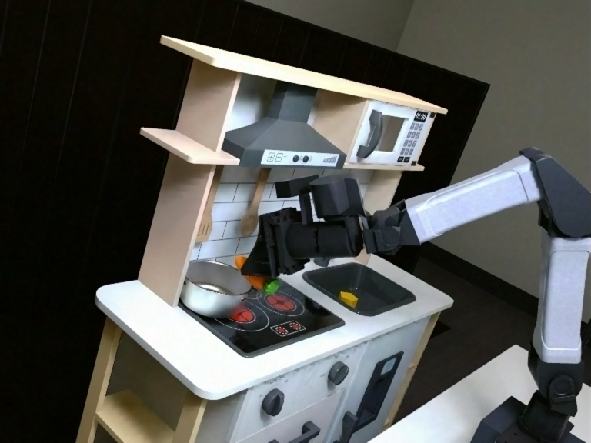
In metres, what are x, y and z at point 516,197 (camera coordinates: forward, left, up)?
(0.834, -0.305, 0.033)

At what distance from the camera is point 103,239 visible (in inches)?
75.89

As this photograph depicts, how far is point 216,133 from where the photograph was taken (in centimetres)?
88.2

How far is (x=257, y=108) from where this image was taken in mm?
1027

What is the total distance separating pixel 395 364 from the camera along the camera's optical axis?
1285 millimetres

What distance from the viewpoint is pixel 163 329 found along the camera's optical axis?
89.8 cm

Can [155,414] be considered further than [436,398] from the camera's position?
No

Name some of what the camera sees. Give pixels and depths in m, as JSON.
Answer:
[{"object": "silver pot", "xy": [222, 298], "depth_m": 0.947}, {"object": "microwave", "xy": [396, 138], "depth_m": 1.252}, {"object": "oven knob", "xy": [333, 374], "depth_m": 1.055}, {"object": "wooden spoon", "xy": [245, 227], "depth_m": 1.108}]

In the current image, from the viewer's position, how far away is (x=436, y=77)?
2.576m

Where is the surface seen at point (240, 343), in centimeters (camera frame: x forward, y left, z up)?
(92.3, 8.4, -18.6)

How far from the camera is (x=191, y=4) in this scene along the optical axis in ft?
5.694

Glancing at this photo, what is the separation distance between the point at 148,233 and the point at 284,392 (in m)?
1.228

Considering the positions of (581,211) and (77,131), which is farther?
(77,131)

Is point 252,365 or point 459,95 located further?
point 459,95

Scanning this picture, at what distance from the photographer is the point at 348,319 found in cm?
112.9

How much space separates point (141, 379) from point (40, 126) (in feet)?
2.806

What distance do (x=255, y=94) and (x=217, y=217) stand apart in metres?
0.225

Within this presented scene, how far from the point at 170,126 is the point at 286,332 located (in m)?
1.052
